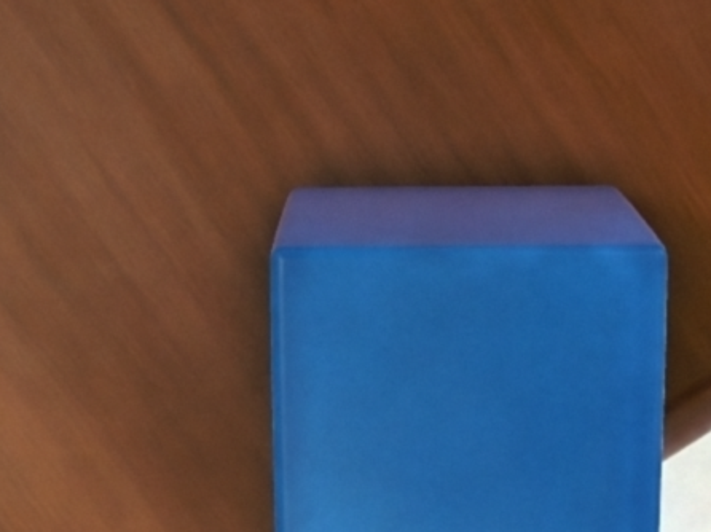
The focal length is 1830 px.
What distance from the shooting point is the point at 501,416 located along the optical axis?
134 millimetres

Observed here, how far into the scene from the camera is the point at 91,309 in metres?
0.165

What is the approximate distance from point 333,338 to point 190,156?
0.035 m

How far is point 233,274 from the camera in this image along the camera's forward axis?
0.164 m

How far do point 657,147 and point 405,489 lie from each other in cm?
4.3

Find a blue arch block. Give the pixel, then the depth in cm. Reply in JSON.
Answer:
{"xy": [421, 510], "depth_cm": 13.6}

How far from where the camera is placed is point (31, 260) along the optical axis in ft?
0.539

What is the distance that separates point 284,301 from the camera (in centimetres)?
13.3

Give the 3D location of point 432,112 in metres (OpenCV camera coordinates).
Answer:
(0.007, -0.013, 0.160)

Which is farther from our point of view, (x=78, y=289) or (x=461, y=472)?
(x=78, y=289)

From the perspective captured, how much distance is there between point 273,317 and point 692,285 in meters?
0.046

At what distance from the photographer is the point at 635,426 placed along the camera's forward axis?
0.439 feet

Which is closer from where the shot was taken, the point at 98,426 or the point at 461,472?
the point at 461,472

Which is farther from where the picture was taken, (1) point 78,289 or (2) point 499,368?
(1) point 78,289

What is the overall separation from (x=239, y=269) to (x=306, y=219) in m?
0.021

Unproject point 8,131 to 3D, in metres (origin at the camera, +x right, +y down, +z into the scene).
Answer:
(-0.030, -0.012, 0.162)

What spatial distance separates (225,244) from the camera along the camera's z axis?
0.536 feet

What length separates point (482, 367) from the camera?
133 mm
